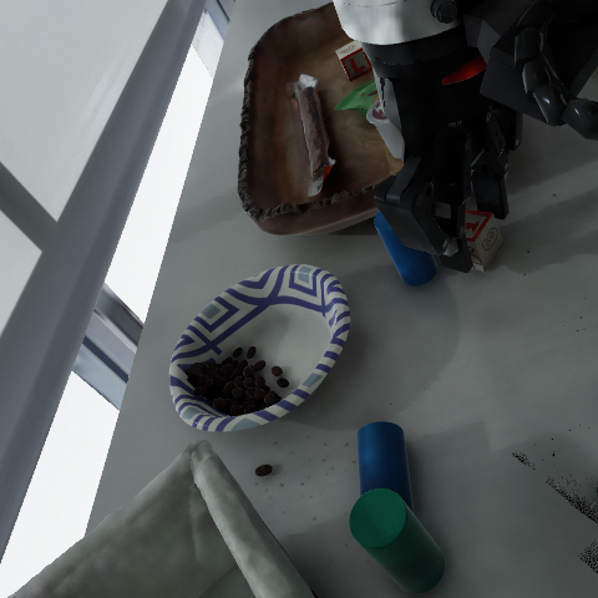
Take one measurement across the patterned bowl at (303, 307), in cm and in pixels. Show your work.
Physical size: about 14.5 cm
Edge pixels: (174, 406), (344, 292)
Size in pixels = sqrt((344 - 174)^2 + (406 - 292)^2) = 205 px
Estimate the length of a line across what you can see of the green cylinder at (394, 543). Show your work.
Physical size: about 2.8 cm
Edge pixels: (377, 561), (419, 521)
Size in pixels = sqrt((419 - 377)^2 + (561 - 521)^2) = 58 px
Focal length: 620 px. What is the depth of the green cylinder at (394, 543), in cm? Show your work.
Depth = focal length * physical size / size in pixels = 620 * 2.8 / 58 = 29.9 cm
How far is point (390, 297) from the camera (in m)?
0.469
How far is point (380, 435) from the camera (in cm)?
35.5
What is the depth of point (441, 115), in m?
0.326
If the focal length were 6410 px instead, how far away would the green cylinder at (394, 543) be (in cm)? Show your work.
Depth = focal length * physical size / size in pixels = 6410 * 2.8 / 58 = 309.4 cm
